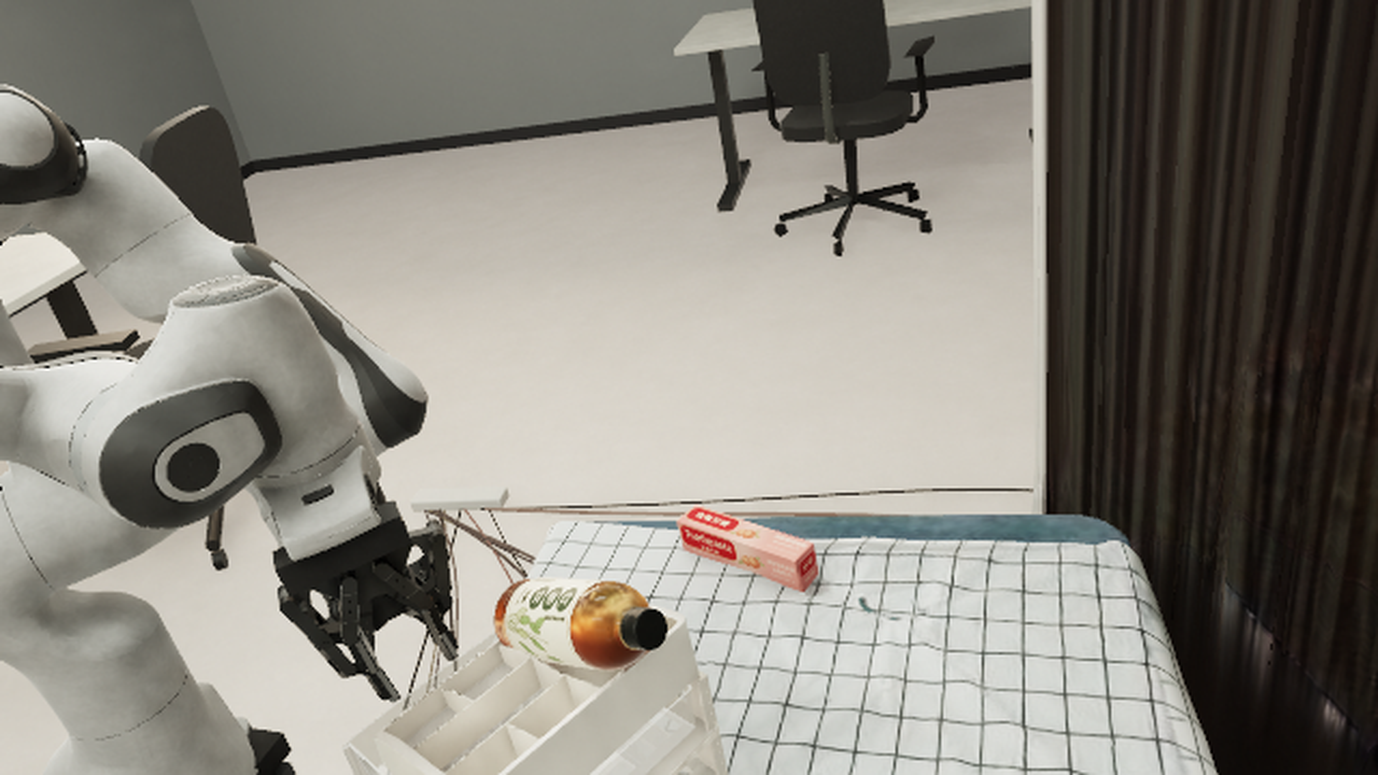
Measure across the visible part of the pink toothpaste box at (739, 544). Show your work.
Physical size: about 18.3 cm
Opposite edges: (678, 524), (818, 570)
Size in the image = sqrt((818 - 678)^2 + (570 - 524)^2) = 147 px
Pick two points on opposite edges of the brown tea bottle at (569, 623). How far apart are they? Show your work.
Physical size: about 6.4 cm
Opposite edges: (566, 665), (574, 579)
Size in the image = sqrt((574 - 566)^2 + (665 - 579)^2) = 86 px
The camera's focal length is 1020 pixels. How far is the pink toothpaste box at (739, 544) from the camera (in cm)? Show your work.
Depth = focal length * physical size / size in the image = 1020 * 18.3 / 147 = 127.0 cm
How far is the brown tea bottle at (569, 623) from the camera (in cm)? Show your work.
Depth = focal length * physical size / size in the image = 1020 * 6.4 / 86 = 75.9 cm
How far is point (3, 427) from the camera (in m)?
0.672
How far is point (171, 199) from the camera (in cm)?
100.0
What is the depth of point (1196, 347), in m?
1.196
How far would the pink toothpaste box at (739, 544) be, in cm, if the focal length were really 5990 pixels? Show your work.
Depth = focal length * physical size / size in the image = 5990 * 18.3 / 147 = 745.7 cm
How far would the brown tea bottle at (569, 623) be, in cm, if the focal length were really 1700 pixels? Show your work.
Depth = focal length * physical size / size in the image = 1700 * 6.4 / 86 = 126.5 cm
